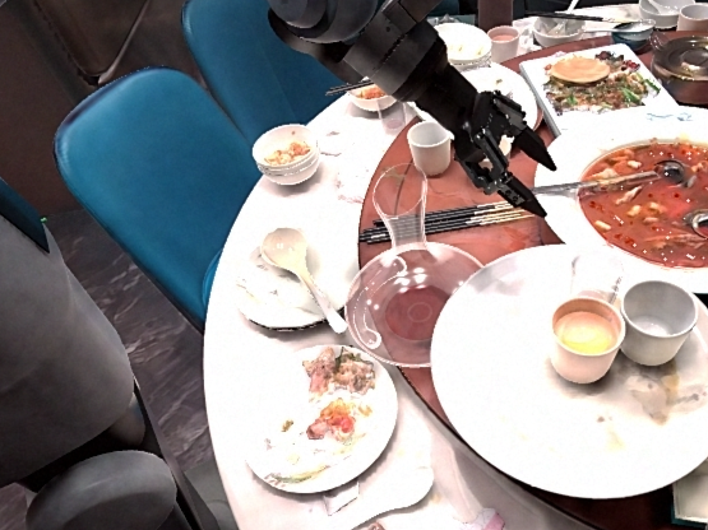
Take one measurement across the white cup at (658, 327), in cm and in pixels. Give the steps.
Physical span ≈ 8.8 cm
Opposite edges: (658, 279), (658, 364)
Span in pixels = 364 − 279 = 85 px
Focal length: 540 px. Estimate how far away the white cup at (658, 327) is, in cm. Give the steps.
Depth = focal length × physical span ÷ span in pixels = 540 × 8.8 ÷ 85 = 55.9 cm
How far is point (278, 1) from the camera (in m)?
0.456
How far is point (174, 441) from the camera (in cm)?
157.8
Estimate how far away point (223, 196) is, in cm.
141.5
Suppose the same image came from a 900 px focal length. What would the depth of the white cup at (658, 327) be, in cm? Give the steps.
Depth = focal length × physical span ÷ span in pixels = 900 × 8.8 ÷ 85 = 93.2 cm
